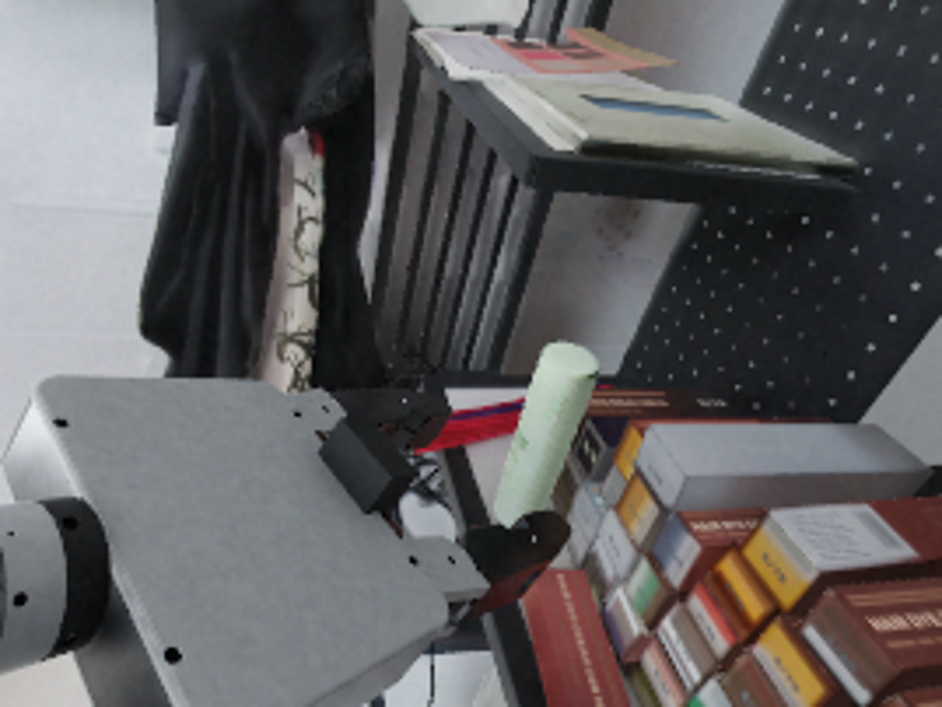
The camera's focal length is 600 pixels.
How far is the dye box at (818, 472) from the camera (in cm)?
41.2
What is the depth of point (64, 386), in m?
0.234
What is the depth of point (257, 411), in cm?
29.5
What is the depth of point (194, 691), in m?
0.162
